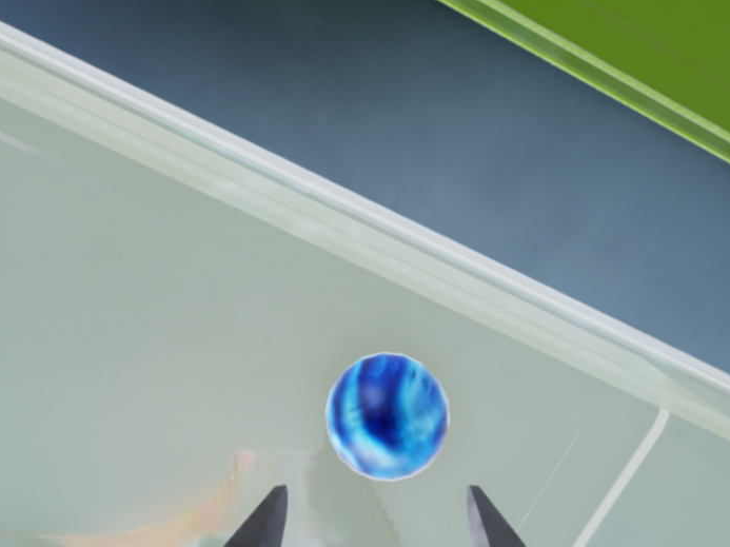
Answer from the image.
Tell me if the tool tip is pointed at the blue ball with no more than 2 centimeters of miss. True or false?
true
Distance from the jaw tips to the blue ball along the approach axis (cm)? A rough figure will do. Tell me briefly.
The blue ball: 1 centimeter.
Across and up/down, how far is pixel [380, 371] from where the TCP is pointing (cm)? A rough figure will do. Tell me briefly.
Shift it 0 centimeters right and 2 centimeters up.
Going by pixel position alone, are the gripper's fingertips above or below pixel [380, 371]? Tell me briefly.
The gripper's fingertips appear below pixel [380, 371] in the image.
